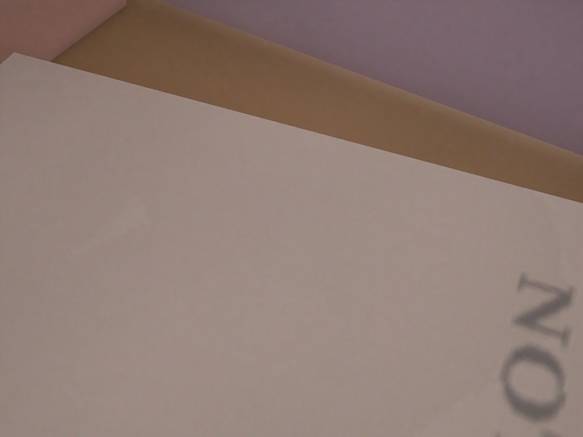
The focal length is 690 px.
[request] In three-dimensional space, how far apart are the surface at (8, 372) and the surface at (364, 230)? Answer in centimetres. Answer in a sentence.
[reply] The distance from the surface at (8, 372) to the surface at (364, 230) is 9.7cm.
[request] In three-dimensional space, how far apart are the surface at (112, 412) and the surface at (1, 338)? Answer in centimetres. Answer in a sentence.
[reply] The distance from the surface at (112, 412) to the surface at (1, 338) is 3.4cm.
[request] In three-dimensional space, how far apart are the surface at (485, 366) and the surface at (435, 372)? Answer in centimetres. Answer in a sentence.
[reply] The distance from the surface at (485, 366) to the surface at (435, 372) is 1.2cm.
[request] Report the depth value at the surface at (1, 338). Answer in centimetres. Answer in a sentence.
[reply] In this image, the depth of the surface at (1, 338) is roughly 16.3cm.
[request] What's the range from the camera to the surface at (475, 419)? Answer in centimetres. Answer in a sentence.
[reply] From where the picture was taken, the surface at (475, 419) is about 15.5cm away.
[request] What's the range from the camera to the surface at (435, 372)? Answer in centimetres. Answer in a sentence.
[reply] As far as I can tell, the surface at (435, 372) is 16.3cm from the camera.
